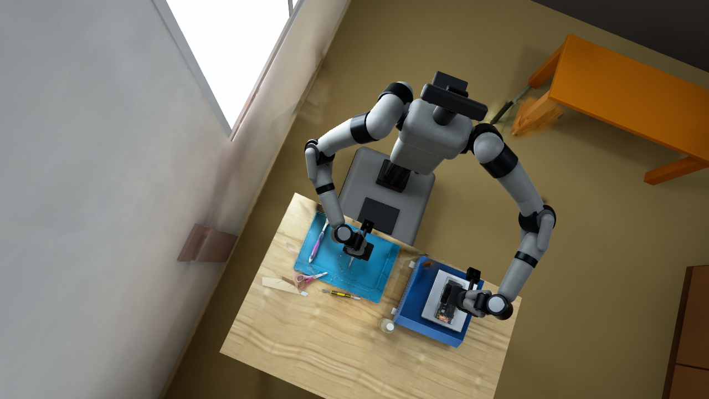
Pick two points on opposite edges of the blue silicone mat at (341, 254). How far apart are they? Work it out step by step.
Physical span ≈ 36.0 cm
Edges: (304, 239), (389, 274)
Apparent span = √((389 - 304)² + (274 - 239)²) = 92 px
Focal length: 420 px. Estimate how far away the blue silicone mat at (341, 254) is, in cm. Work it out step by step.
Depth = focal length · physical span / apparent span = 420 · 36.0 / 92 = 164.3 cm
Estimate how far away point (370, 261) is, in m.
1.648
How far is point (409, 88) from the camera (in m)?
1.285
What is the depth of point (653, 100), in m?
2.298
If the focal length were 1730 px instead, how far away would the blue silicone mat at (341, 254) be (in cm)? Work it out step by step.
Depth = focal length · physical span / apparent span = 1730 · 36.0 / 92 = 677.0 cm
